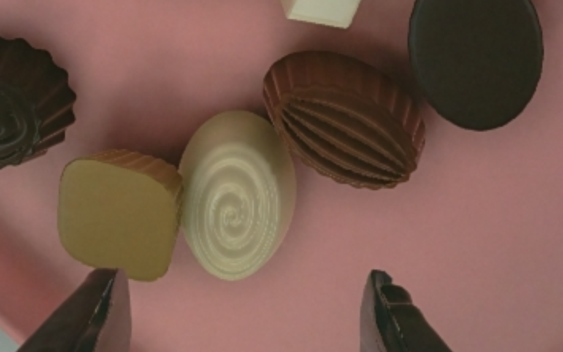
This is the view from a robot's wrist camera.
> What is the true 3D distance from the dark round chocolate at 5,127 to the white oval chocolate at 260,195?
56 millimeters
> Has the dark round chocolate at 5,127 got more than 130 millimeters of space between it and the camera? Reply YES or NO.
YES
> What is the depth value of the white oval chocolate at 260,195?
250 millimeters
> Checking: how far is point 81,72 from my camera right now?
252 millimeters
